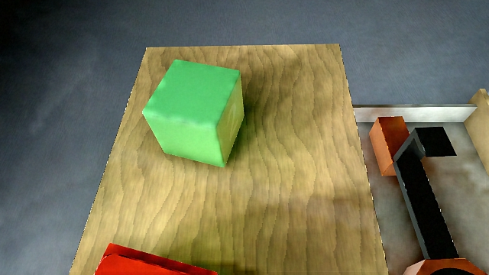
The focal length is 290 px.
Q1. From this vantage point, how far off is the green cube block at [206, 119]? Answer in cm. Return JSON.
A1. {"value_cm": 10.2}

Q2. What does the green cube block at [206, 119] measure across? Answer in cm. Return JSON.
A2. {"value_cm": 4.2}

